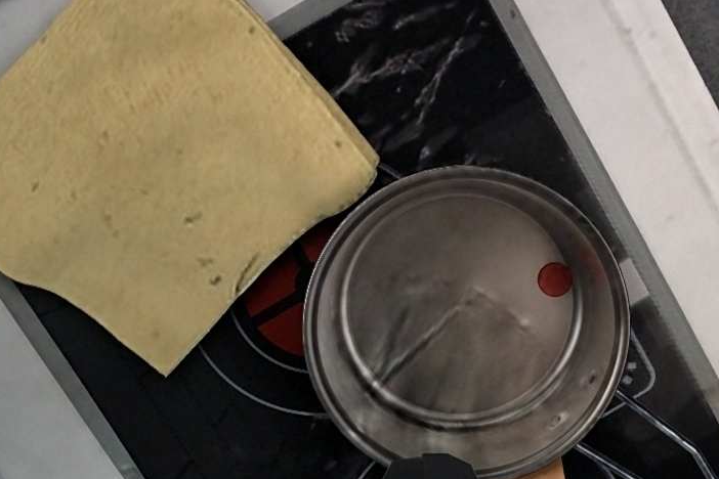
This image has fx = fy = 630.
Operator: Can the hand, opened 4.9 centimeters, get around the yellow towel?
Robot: No
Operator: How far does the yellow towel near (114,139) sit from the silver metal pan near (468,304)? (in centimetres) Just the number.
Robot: 12.5
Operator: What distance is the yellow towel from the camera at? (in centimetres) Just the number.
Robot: 19.8
